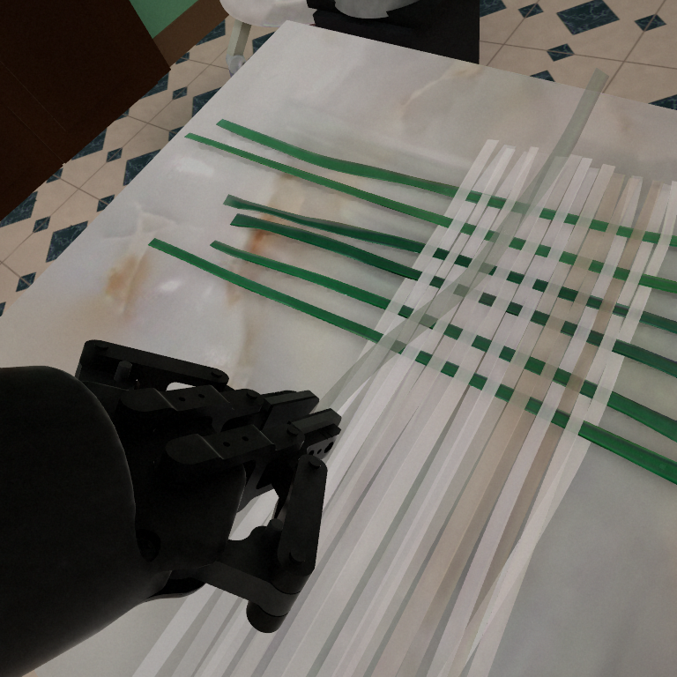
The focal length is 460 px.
What's the depth of the translucent plastic strip at 436,310 in this frame? Answer in a sentence.
Measured from the camera, the translucent plastic strip at 436,310 is 10.0 inches away.
What distance separates the point at 3,509 from the camera? Answer in a sentence.
The depth of the point at 3,509 is 3.5 inches.
From this vantage point, how far off is the point at 103,578? Answer in a sentence.
From the viewpoint of this photo, the point at 103,578 is 4.1 inches away.
Can you tell if the point at 58,581 is more than 9 inches away from the camera? Write 1 for yes and 0 for no.
0
